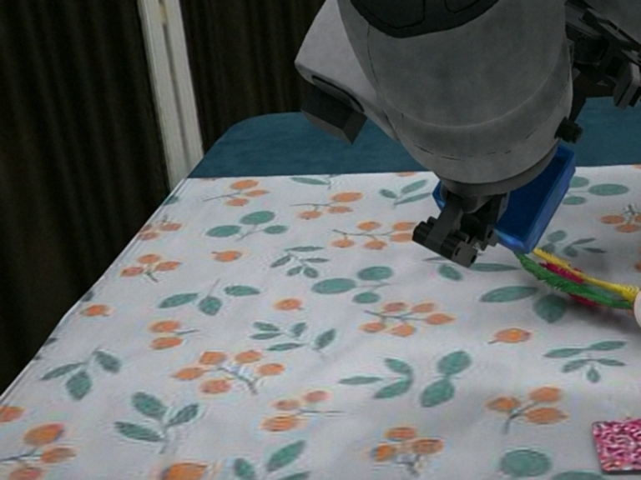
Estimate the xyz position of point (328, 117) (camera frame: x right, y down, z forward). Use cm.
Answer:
(0.4, -6.0, 64.4)

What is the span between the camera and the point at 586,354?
0.880 meters

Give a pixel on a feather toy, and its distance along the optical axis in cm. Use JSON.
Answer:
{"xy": [565, 279], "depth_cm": 94.0}

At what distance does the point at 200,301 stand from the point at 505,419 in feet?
1.020

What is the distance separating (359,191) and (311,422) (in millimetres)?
422

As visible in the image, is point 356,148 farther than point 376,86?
Yes

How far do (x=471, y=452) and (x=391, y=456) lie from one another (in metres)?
0.048

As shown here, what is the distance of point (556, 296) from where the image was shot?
0.969 m

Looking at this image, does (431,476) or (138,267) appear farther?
(138,267)

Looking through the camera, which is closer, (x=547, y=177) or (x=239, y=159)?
(x=547, y=177)

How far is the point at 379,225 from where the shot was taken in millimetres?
1140

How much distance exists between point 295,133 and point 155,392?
1.874ft

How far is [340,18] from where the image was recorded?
24.65 inches

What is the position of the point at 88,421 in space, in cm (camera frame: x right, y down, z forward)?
(-15.6, 12.2, 87.4)

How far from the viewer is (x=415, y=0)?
1.517 feet

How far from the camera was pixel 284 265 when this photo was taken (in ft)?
3.549

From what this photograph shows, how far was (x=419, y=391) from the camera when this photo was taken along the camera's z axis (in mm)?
860

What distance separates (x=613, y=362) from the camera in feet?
2.843
